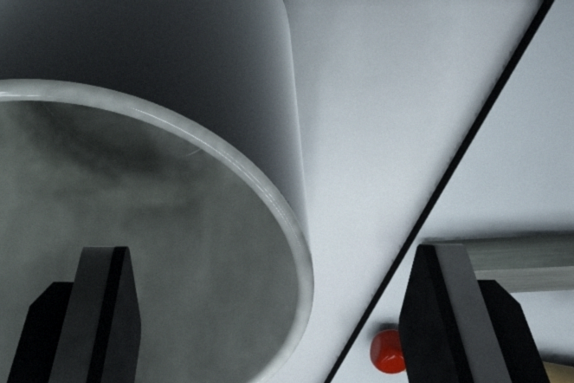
> find the forward offset of the surface at (71, 175) from the fingertips along the tool axis
The surface at (71, 175) is 3.1 inches ahead.
> fingertips to the surface at (51, 5), forward component along the gripper's axis only?
The surface at (51, 5): 1.1 inches.
> How far to the left or right of where the gripper is pointing is the surface at (51, 5)?
I'd say 1.4 inches left.
> Tell me which way, left or right, the TCP should go for the surface at (71, 175).
Left, judging by the image.
